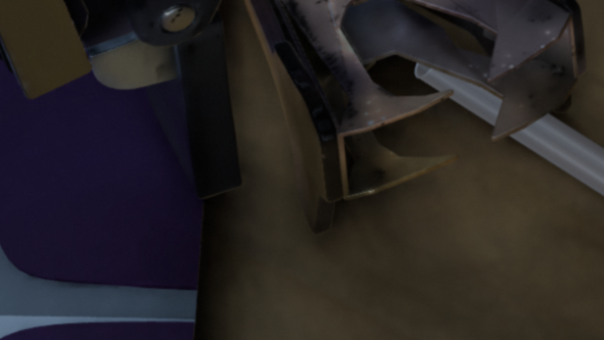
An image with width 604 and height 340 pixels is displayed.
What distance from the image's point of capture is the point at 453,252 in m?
0.525

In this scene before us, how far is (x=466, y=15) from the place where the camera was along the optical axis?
520 millimetres

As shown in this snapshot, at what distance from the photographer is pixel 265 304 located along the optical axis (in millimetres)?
521

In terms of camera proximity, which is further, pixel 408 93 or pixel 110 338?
pixel 408 93

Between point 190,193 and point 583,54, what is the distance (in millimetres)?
60

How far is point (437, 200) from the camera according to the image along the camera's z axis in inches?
20.90

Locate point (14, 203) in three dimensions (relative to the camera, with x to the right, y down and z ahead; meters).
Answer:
(-0.041, 0.005, 0.526)

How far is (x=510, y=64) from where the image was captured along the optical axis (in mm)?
512

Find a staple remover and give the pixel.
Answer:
(331, 4)

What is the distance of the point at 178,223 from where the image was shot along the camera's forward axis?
1.712ft

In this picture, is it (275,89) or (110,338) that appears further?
(275,89)

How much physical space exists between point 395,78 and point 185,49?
0.058 meters

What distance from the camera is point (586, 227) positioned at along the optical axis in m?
0.527

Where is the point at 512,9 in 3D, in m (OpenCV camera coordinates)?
(0.030, -0.023, 0.519)

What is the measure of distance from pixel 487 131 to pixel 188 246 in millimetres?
50

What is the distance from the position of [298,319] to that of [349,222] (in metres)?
0.018

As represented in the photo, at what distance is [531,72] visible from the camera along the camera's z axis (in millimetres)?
527
